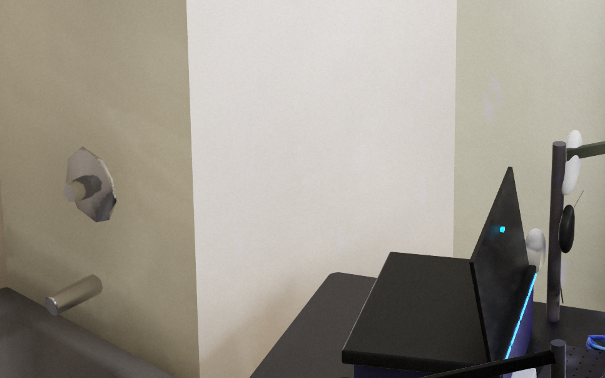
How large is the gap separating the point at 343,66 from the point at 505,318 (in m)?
0.96

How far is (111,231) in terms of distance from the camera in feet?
17.09

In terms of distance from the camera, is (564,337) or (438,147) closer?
(564,337)

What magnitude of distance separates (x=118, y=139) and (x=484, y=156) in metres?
0.87

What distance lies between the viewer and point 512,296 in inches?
174.78

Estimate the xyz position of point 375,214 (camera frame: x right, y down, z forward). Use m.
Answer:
(0.164, 0.057, 5.363)

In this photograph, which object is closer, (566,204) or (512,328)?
(512,328)

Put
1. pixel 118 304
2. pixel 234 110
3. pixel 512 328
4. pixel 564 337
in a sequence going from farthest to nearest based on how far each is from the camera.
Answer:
pixel 118 304 → pixel 234 110 → pixel 564 337 → pixel 512 328

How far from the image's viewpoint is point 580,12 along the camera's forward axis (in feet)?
16.62

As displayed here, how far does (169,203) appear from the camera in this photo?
5015 millimetres

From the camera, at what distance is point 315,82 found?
509.7 cm

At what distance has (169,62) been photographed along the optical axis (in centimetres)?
487.0

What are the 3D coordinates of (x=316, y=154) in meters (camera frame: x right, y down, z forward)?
(0.030, -0.075, 5.167)

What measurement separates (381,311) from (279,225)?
2.492 feet

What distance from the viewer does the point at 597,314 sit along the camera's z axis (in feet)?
15.54

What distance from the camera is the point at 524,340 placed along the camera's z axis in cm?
455.5

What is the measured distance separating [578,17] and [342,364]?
100.3 centimetres
